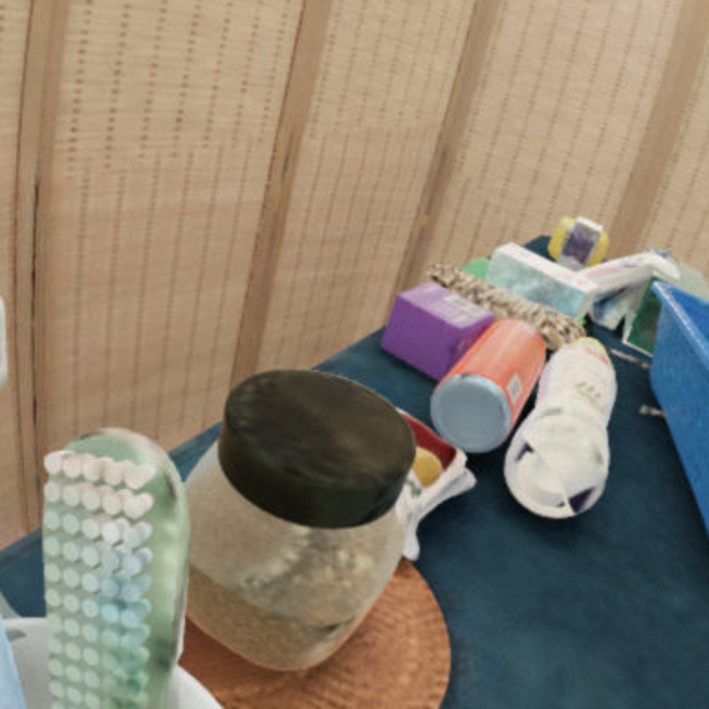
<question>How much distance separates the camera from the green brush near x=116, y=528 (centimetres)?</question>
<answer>10.1 cm</answer>
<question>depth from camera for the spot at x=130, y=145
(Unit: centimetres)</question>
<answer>87.4 cm</answer>
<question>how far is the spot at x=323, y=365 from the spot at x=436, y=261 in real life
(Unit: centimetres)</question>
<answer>118.9 cm</answer>
